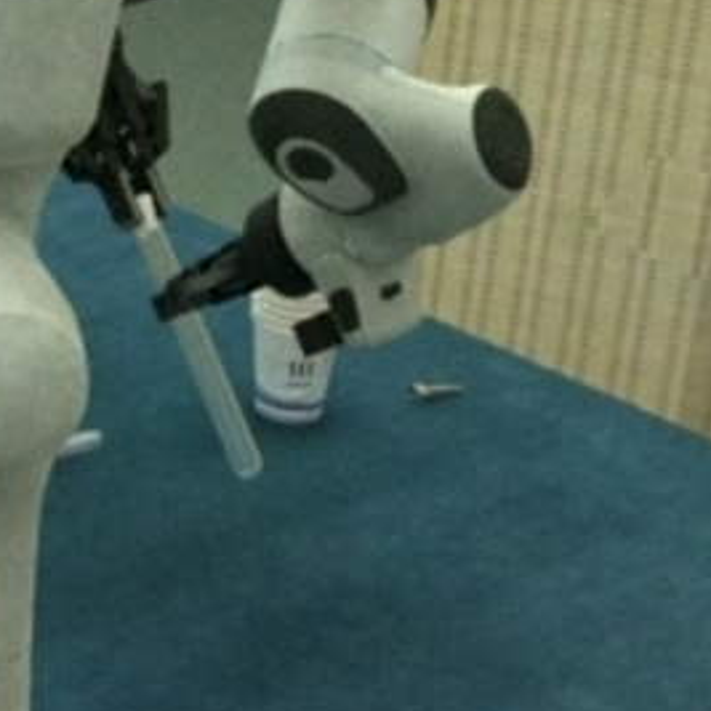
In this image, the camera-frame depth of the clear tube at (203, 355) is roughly 1.86 metres.
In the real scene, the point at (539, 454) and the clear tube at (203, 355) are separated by 0.33 metres, point to point.
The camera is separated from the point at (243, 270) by 1.76 metres.
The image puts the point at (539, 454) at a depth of 2.05 metres.
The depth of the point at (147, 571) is 1.81 metres.
